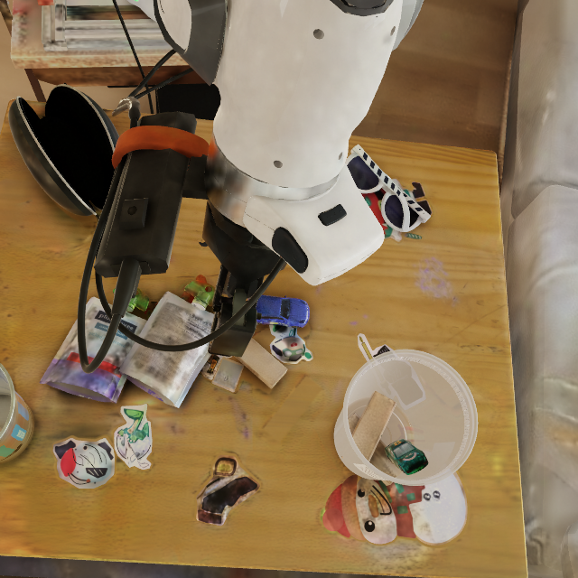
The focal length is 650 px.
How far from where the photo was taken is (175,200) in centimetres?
42.9

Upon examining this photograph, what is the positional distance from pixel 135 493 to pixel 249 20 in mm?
473

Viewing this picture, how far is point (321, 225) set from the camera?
41.0 cm

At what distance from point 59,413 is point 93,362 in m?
0.302

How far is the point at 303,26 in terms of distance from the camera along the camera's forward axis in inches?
12.39

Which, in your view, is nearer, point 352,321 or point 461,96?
point 352,321

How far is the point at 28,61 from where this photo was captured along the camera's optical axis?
1.108m

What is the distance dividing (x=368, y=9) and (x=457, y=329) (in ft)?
1.579

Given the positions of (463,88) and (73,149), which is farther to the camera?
(463,88)

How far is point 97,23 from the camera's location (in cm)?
110.2

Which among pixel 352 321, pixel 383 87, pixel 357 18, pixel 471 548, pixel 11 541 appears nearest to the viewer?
pixel 357 18

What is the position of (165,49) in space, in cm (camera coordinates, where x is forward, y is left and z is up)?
(113.4, 21.7, 42.1)

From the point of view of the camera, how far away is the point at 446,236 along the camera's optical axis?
0.775 meters

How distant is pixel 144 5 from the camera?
1.105 metres

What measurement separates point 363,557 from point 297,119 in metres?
0.461

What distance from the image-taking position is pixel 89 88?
1894 millimetres

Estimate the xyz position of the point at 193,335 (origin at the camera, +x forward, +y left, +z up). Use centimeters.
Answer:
(67.8, 10.0, -4.9)

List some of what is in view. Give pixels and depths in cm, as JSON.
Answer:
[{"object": "teal toy car", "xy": [403, 457], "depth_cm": 60.3}, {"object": "white sunglasses", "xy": [405, 209], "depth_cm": 76.3}, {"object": "black case", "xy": [77, 121], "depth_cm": 77.2}, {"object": "wooden block", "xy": [266, 368], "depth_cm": 67.8}]
